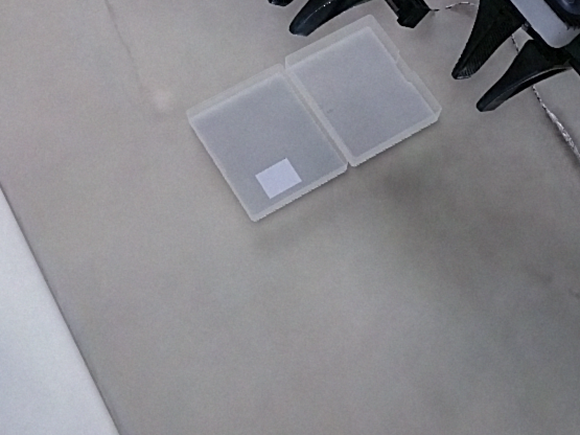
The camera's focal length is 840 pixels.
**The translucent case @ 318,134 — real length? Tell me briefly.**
close to 0.184 m

